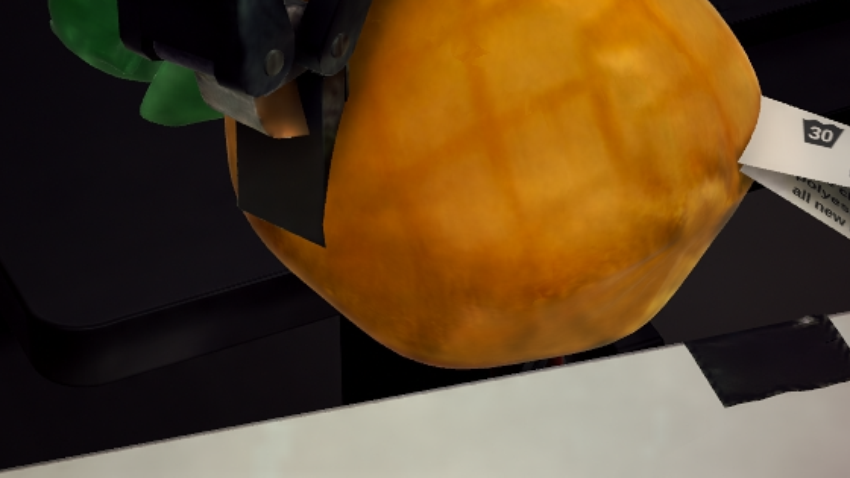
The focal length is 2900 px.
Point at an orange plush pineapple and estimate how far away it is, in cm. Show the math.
Pixel: (504, 149)
Opposite edges: (516, 364), (714, 7)
Size in pixels = √((714 − 516)² + (364 − 7)²) = 408 px
Real size ≈ 7.4 cm
Depth = focal length × real size ÷ size in pixels = 2900 × 7.4 ÷ 408 = 52.6 cm
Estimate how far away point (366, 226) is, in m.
0.504
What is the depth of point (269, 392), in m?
2.125
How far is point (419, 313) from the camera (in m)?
0.513
